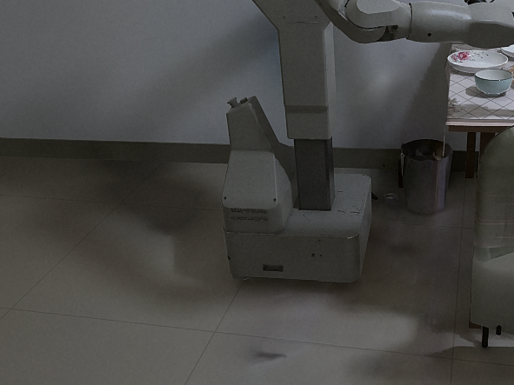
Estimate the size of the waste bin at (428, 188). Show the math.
Real size ≈ 34.2 cm
Endpoints: (426, 139), (426, 213)
Size in pixels = 213 − 139 = 74 px
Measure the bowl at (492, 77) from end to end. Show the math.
Real size ≈ 11.2 cm
Endpoints: (474, 82), (512, 82)
Size in pixels = 512 − 474 = 38 px
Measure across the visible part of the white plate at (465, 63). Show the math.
Real size ≈ 20.5 cm
Endpoints: (448, 61), (507, 61)
Size in pixels = 507 − 448 = 59 px
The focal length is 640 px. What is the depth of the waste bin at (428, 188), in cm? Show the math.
Distance = focal length × real size ÷ size in pixels = 640 × 34.2 ÷ 74 = 295.8 cm
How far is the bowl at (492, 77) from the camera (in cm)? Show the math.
Distance = focal length × real size ÷ size in pixels = 640 × 11.2 ÷ 38 = 188.6 cm
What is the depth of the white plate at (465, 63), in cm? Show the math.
Distance = focal length × real size ÷ size in pixels = 640 × 20.5 ÷ 59 = 222.4 cm
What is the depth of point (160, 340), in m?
2.163
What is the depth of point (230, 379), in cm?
198.5
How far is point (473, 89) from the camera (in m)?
2.057
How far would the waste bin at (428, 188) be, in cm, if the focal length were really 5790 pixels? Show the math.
Distance = focal length × real size ÷ size in pixels = 5790 × 34.2 ÷ 74 = 2675.9 cm
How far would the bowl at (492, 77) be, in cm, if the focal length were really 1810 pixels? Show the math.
Distance = focal length × real size ÷ size in pixels = 1810 × 11.2 ÷ 38 = 533.5 cm
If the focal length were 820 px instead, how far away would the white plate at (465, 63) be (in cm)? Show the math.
Distance = focal length × real size ÷ size in pixels = 820 × 20.5 ÷ 59 = 284.9 cm
